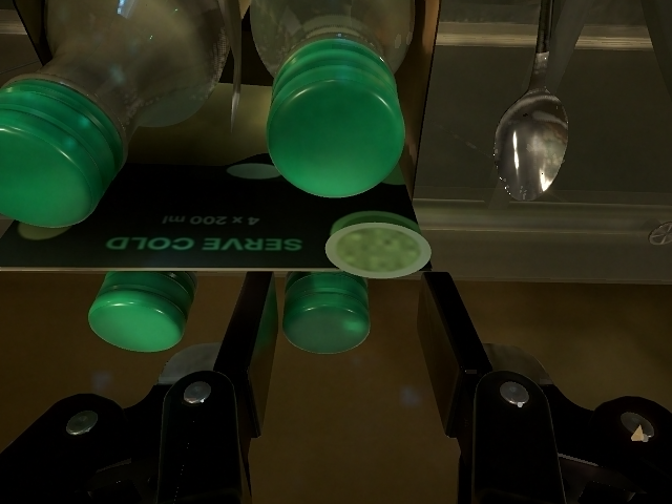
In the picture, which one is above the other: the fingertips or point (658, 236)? point (658, 236)
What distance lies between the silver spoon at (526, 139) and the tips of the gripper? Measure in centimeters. 19.7 centimetres
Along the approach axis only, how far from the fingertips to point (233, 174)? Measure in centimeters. 2.4 centimetres
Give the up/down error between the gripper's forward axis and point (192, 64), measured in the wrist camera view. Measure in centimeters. 5.7 centimetres up
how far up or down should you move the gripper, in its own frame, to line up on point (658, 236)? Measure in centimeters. 8.7 centimetres down
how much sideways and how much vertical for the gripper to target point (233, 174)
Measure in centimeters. 3.5 centimetres left, 2.7 centimetres up
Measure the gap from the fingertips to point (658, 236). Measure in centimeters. 32.5 centimetres
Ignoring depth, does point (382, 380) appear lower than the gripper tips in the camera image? yes
